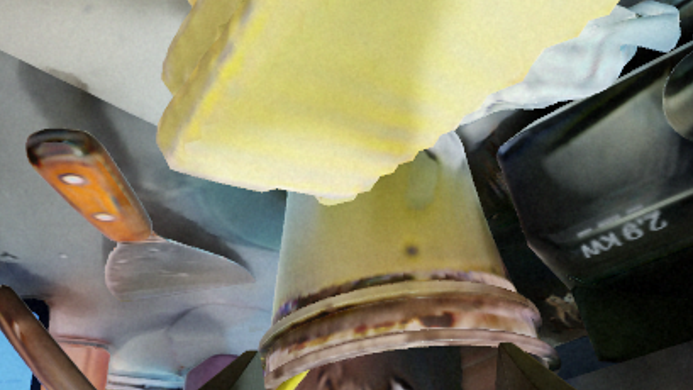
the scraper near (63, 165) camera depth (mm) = 188
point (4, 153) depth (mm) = 250
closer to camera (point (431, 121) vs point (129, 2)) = point (431, 121)
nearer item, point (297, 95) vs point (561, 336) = point (297, 95)
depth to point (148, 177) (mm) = 273
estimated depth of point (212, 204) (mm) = 298
